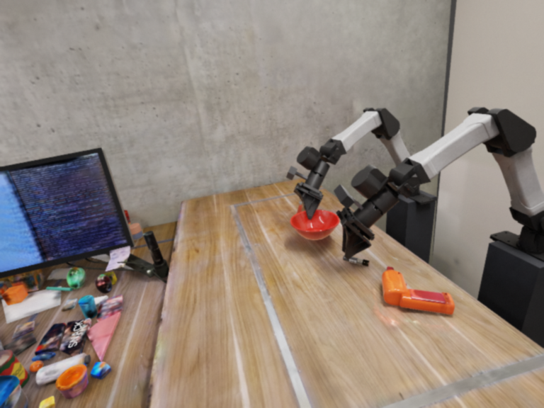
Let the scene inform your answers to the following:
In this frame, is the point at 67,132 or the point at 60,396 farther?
the point at 67,132

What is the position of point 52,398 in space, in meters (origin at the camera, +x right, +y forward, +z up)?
(-0.495, 0.633, -0.438)

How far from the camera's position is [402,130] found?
1.699 meters

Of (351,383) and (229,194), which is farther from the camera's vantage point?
(229,194)

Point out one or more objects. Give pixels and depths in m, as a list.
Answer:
- red bowl (321,223): 0.988 m
- dark red ellipsoid (102,282): 1.012 m
- orange cube (18,293): 1.029 m
- pink triangular slab (105,331): 0.847 m
- orange electric screwdriver (418,301): 0.629 m

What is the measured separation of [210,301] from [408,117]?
5.098ft

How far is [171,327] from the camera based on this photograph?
2.248ft

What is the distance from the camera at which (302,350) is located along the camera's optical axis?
1.921 feet

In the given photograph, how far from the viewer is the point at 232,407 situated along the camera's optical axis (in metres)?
0.495

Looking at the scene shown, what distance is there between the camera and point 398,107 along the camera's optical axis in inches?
64.67

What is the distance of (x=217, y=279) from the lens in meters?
0.843

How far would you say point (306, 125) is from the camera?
1.560 meters

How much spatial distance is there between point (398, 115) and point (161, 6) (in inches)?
53.12

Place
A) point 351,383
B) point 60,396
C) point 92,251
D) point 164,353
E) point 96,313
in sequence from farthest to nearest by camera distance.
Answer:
point 92,251
point 96,313
point 60,396
point 164,353
point 351,383

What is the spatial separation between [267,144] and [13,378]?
129.1 cm

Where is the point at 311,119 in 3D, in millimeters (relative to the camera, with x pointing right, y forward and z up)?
(217, 1554, 468)

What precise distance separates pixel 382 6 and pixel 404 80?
0.398 m

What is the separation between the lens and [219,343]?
0.626 meters
